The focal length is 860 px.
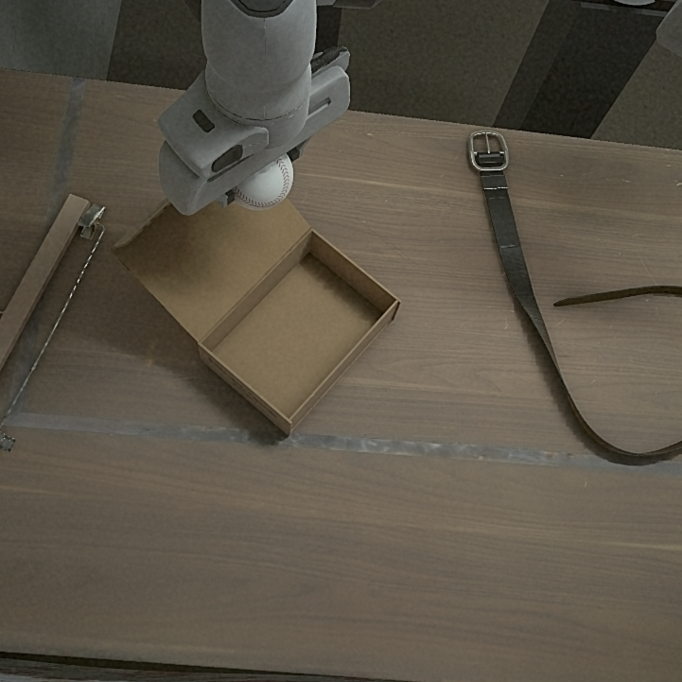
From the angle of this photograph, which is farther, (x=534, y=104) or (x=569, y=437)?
(x=534, y=104)

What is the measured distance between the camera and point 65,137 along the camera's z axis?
3.789ft

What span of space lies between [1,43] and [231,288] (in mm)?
781

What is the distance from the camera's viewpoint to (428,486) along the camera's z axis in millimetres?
1045

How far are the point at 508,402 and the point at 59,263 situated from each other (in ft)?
1.960

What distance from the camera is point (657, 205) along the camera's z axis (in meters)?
1.200

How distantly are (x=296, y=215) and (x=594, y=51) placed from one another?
659 mm

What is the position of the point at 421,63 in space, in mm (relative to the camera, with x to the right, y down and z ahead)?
(214, -738, 2287)

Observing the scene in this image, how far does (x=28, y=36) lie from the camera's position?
160.6cm

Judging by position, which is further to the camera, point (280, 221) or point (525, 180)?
point (525, 180)

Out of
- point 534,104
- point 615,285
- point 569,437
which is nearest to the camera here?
point 569,437

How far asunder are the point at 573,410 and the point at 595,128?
729mm

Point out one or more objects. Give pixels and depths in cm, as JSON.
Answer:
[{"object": "brown cardboard package", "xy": [316, 336], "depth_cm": 109.2}, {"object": "dark belt", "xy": [514, 256], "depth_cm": 114.7}, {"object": "wooden hanger", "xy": [78, 212], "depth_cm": 110.5}]

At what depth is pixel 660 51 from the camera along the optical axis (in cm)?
236.9

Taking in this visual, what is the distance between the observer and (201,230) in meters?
1.005

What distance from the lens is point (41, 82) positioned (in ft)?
3.867

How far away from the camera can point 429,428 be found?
42.08 inches

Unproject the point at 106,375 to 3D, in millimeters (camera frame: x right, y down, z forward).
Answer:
(-287, 43, 1055)
